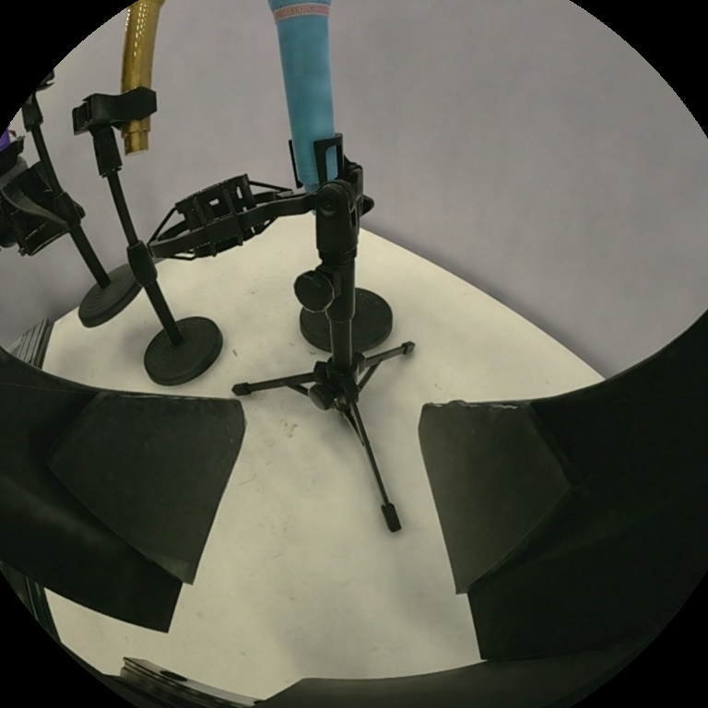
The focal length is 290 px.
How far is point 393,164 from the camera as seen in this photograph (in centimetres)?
43.0

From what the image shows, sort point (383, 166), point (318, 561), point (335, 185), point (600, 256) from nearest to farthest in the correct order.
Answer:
point (335, 185) → point (318, 561) → point (600, 256) → point (383, 166)

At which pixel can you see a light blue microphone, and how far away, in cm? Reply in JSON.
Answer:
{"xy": [319, 123], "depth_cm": 14.9}

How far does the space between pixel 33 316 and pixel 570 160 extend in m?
1.027

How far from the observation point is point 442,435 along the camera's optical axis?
7.0 centimetres

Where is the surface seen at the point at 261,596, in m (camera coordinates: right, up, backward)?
(-0.068, -0.177, -0.148)

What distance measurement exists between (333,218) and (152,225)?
61.9cm

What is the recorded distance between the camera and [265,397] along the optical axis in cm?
27.5

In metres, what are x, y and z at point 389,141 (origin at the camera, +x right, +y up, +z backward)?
(0.063, 0.375, -0.405)

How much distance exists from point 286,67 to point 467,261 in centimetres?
38.3

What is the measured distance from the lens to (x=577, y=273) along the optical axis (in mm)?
279

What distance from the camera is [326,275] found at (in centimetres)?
14.3

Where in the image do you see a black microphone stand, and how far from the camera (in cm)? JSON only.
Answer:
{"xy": [326, 287], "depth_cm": 13.6}

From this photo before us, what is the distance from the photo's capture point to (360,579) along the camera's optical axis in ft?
0.532

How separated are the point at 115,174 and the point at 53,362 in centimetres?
38.6

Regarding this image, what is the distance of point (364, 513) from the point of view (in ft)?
0.652

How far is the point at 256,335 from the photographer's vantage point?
338 millimetres

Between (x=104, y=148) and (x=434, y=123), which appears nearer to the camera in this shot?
(x=104, y=148)

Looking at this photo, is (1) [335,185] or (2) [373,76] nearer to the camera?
(1) [335,185]
